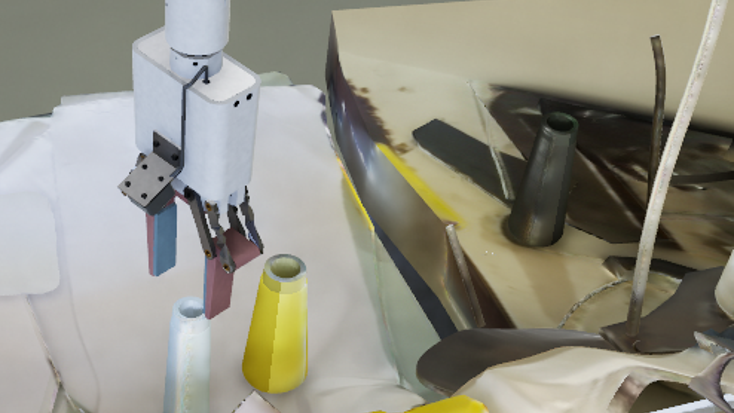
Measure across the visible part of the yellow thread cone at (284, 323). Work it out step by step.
Physical size ≈ 4.3 cm
Opposite edges: (251, 323), (307, 323)
Size in the image = 307 − 251 = 56 px
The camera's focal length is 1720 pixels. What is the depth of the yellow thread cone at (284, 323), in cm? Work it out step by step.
Depth = focal length × physical size ÷ size in the image = 1720 × 4.3 ÷ 56 = 132.1 cm
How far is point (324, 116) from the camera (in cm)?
161.6
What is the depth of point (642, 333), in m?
1.352
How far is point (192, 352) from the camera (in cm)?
126.1
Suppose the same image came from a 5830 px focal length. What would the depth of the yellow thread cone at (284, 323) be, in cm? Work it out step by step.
Depth = focal length × physical size ÷ size in the image = 5830 × 4.3 ÷ 56 = 447.7 cm
